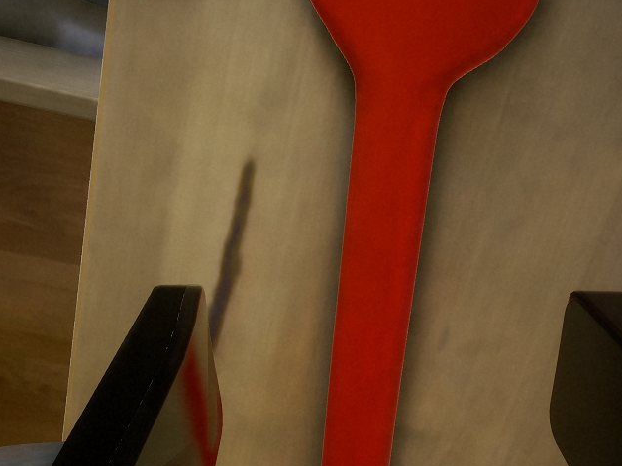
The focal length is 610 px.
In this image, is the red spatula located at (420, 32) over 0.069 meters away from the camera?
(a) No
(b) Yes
(b) Yes
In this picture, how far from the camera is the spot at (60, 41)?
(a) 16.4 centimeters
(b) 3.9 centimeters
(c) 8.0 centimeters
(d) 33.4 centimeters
(d) 33.4 centimeters
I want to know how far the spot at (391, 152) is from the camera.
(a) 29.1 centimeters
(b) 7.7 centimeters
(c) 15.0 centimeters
(c) 15.0 centimeters
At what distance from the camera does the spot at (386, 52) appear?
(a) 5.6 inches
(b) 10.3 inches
(a) 5.6 inches
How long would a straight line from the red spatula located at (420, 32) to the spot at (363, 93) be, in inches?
0.7 inches
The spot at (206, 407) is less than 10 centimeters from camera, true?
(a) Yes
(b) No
(a) Yes
